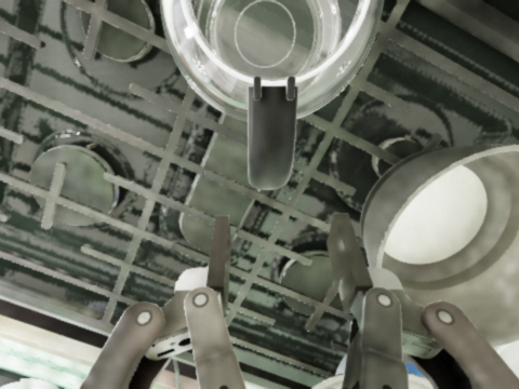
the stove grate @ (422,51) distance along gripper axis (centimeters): 20
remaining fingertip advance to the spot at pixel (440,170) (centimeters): 8
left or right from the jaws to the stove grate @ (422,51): right
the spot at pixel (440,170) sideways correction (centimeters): 13 to the right
